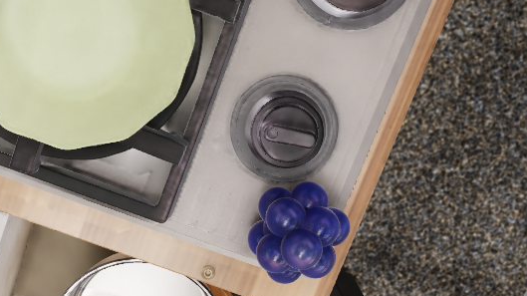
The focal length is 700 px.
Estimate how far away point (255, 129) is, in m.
0.31
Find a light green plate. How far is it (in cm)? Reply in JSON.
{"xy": [43, 53], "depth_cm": 28.9}
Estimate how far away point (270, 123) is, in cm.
30.3
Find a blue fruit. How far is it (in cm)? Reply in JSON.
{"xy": [314, 230], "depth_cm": 30.0}
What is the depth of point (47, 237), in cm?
43.9
